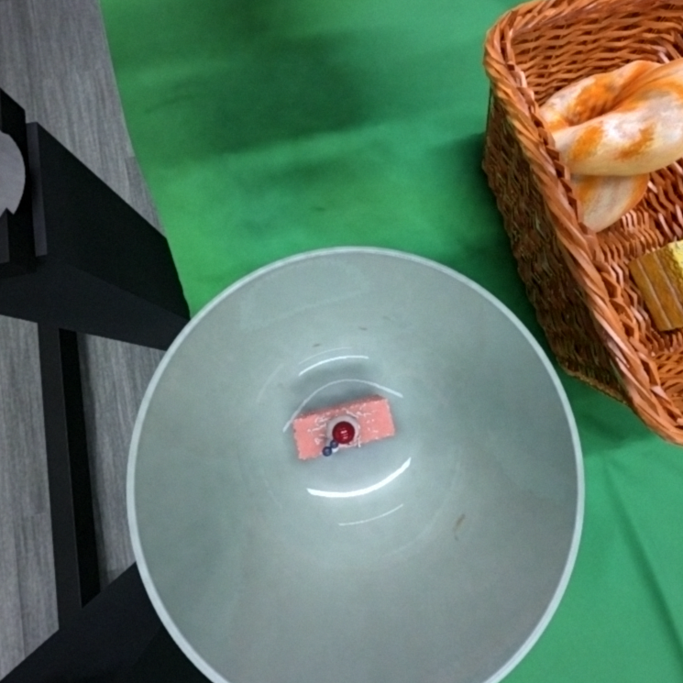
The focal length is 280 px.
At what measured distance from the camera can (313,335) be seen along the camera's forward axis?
20.1cm

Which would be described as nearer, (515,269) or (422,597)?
(422,597)

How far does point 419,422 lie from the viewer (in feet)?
0.69

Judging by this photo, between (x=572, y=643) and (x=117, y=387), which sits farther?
(x=117, y=387)

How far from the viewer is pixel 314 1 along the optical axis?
0.30m

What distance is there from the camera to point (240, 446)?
0.18 meters

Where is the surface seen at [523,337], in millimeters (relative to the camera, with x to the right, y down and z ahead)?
(88, -2, 136)

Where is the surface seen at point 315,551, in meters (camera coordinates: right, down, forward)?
(-0.017, 0.133, 0.175)

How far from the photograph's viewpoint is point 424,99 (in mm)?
281

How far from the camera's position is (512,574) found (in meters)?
0.13

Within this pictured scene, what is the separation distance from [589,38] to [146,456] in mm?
399

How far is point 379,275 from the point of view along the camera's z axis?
0.514ft

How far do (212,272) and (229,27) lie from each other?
0.882 ft

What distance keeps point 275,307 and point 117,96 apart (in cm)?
154.7

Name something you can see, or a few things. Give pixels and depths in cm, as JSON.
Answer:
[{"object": "salmon pink cake", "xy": [358, 414], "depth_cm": 18.0}]

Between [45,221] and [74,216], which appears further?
[74,216]

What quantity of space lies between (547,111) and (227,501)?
36.4 cm

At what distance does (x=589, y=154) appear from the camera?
0.615ft
